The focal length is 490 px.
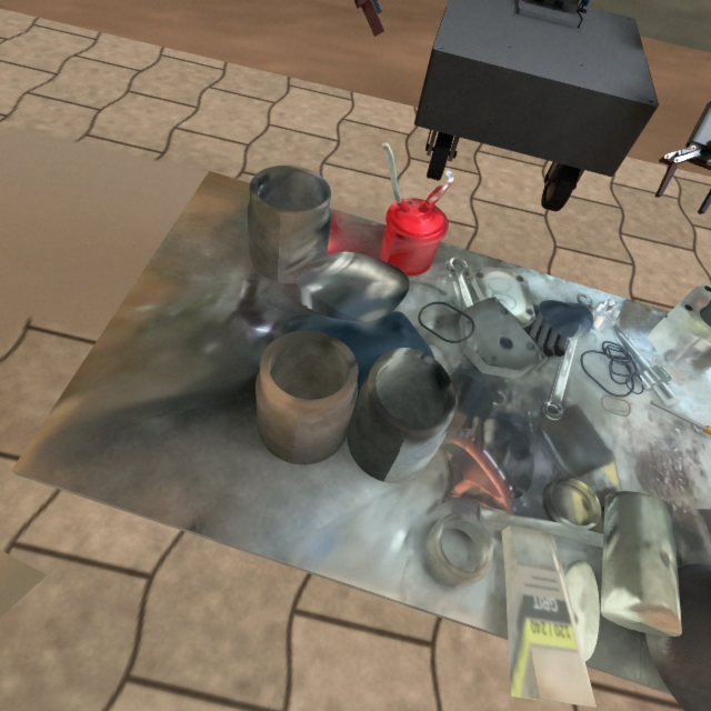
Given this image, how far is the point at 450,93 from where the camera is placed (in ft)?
4.094

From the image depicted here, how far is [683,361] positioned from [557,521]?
366 mm

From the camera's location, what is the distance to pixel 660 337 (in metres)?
0.787

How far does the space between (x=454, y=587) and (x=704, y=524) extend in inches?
13.76

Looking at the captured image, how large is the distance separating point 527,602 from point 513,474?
164mm

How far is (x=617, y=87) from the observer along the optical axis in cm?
119.5

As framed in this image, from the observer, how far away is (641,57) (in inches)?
52.12

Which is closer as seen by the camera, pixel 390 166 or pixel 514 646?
pixel 514 646

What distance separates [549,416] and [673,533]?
19.9cm

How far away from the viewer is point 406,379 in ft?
1.991

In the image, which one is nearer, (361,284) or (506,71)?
(361,284)

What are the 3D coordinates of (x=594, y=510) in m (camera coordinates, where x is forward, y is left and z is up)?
(0.616, -0.300, -0.194)

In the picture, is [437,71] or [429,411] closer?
[429,411]

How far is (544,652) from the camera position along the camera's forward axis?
47.1 cm

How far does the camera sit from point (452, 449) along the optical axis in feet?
2.106

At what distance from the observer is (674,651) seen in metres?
0.509

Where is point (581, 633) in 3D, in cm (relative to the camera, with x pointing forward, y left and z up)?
(51.6, -23.7, -29.2)

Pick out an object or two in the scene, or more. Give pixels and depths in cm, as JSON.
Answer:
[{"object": "hollow brownish cylinder", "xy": [292, 379], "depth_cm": 62.1}, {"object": "thick grey ring", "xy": [446, 569], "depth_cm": 52.9}, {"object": "dark grey emery paper", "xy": [572, 440], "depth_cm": 67.4}, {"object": "grit box", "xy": [529, 593], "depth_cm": 51.2}]
